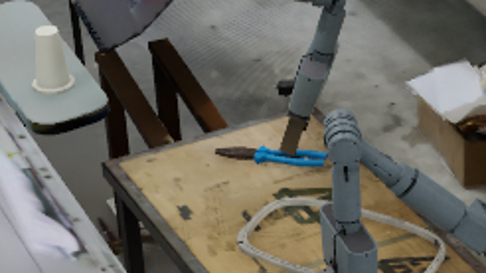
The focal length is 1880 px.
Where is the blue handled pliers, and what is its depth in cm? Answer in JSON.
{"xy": [269, 155], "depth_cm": 351.6}
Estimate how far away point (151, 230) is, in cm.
337.3
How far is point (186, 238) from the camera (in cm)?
331.3
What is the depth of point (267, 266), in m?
3.23
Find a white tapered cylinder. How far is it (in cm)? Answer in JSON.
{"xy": [46, 64], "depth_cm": 367.8}
